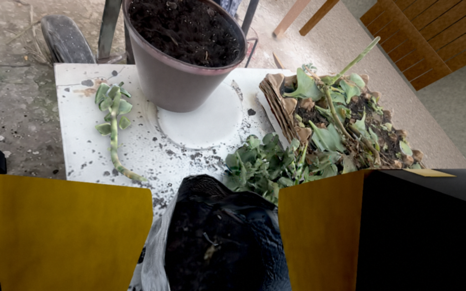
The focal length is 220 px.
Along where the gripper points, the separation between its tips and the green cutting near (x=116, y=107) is two hundred one millimetres.
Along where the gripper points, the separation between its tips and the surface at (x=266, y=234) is one hundred ten millimetres.
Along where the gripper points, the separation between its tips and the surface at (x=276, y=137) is two hundred thirty-two millimetres.
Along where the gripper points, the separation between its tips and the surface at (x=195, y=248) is ninety-two millimetres.
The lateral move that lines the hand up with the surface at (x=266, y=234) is thirty-nine millimetres right.
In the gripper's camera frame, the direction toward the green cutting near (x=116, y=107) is up.
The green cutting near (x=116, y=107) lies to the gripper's left.
